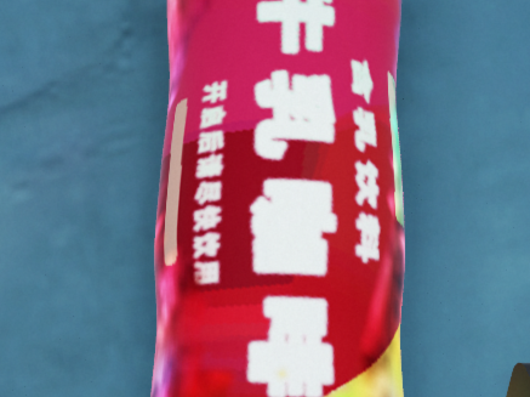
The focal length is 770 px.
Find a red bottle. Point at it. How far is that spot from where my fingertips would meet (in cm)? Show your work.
Where the fingertips would meet: pixel (251, 377), depth ≈ 13.4 cm
Red bottle: pixel (315, 323), depth ≈ 14.1 cm
Forward = object depth - fingertip depth = 14.1 - 13.4 = 0.7 cm
Right of the fingertips ≈ 1.2 cm
Down from the fingertips ≈ -0.9 cm
Distance = √(forward² + right² + down²) = √(0.7² + 1.2² + (-0.9)²) = 1.7 cm
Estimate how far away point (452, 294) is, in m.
0.195
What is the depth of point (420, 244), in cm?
19.8
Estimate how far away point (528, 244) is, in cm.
19.8
